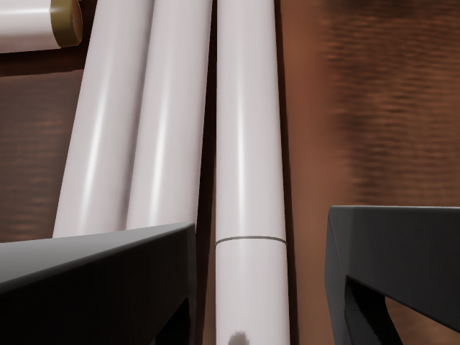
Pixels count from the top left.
the surface at (146, 53) lateral side relative to the gripper - Left.
lateral and vertical gripper move to the surface at (149, 39) - Left by 27 millimetres and up by 31 millimetres.
the surface at (198, 161) distance (gripper tips) - 43 millimetres.
fingertips to the surface at (146, 53) along approach axis - 63 millimetres.
fingertip plane to the surface at (149, 39) - 66 millimetres.
